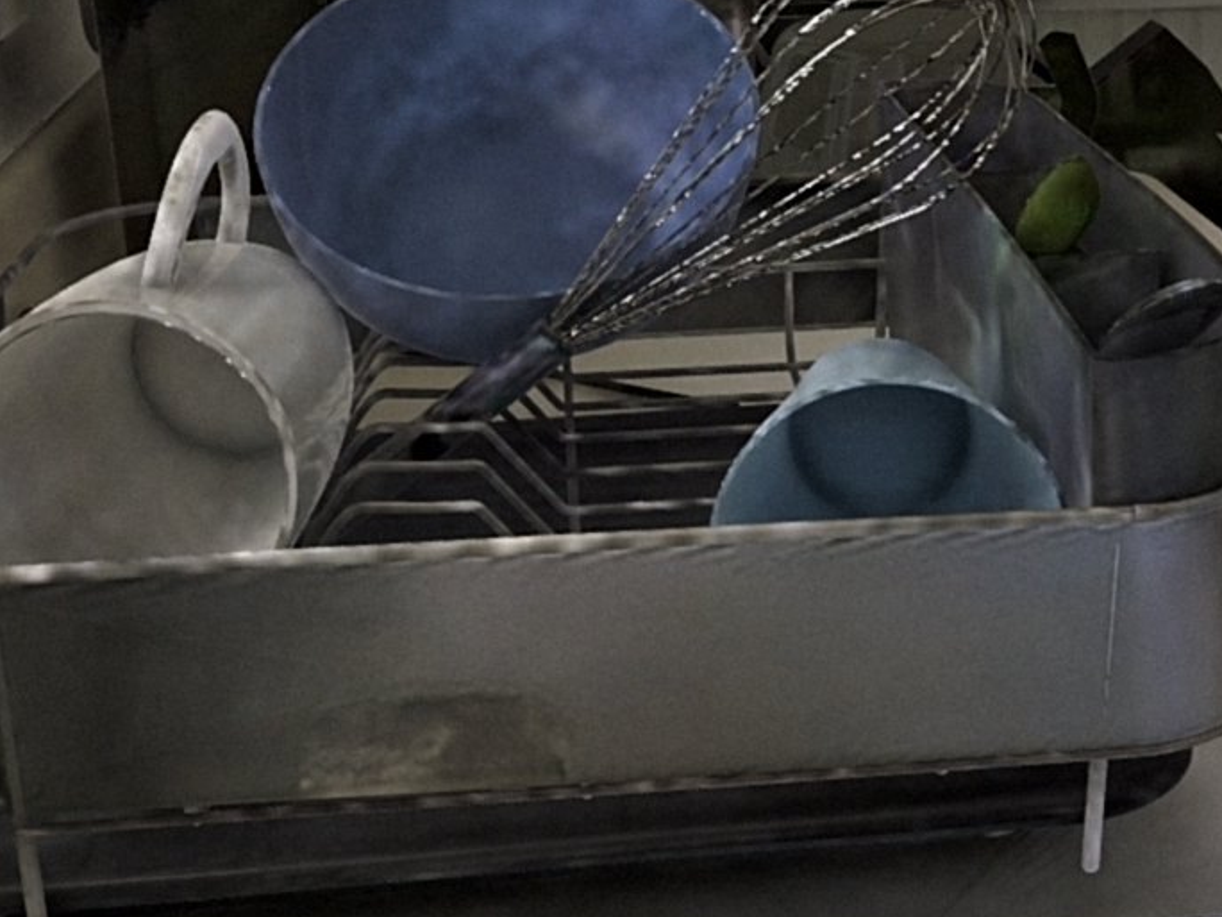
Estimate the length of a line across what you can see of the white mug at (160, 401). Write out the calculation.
True size: about 8.8 cm
Edges: (51, 297), (300, 534)
Size in the image = sqrt((300 - 51)^2 + (534 - 297)^2) = 344 px
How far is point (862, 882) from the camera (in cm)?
51.7
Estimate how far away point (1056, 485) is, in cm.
47.7
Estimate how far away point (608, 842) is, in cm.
47.8
